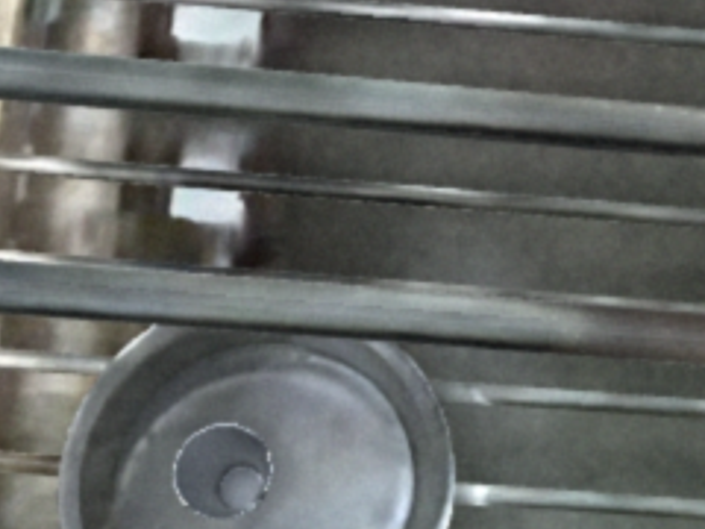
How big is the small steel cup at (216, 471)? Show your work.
Actual size ~ 6.4 cm
Opposite edges: (174, 471), (273, 471)
Apparent size = 273 - 174 = 99 px
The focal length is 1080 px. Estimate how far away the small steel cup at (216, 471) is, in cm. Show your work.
Distance = focal length * actual size / apparent size = 1080 * 6.4 / 99 = 69.8 cm
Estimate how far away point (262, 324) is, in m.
0.33
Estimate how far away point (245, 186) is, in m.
0.83
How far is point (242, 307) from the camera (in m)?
0.33
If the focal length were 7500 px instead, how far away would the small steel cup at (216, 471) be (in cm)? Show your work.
Distance = focal length * actual size / apparent size = 7500 * 6.4 / 99 = 484.8 cm
